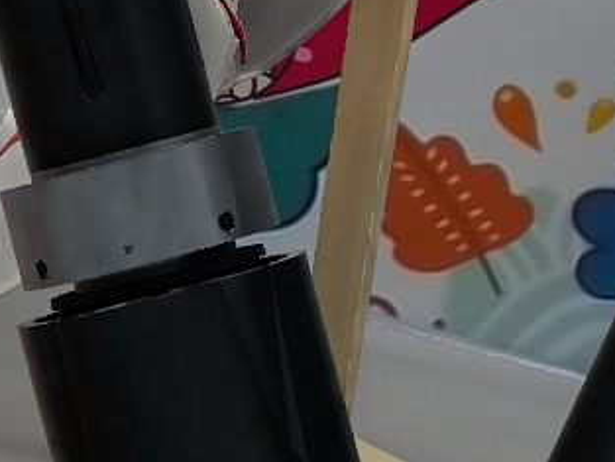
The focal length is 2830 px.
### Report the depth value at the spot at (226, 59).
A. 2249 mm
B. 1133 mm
B

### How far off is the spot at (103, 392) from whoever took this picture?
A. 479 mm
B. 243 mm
A

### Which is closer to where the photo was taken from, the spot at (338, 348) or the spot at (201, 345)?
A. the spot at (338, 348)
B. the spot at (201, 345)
B

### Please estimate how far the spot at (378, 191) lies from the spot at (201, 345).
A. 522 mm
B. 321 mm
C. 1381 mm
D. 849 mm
D

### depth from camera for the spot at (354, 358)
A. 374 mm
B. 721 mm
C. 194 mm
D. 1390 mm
D

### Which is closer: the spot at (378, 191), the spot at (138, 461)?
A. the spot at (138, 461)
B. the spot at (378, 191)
A

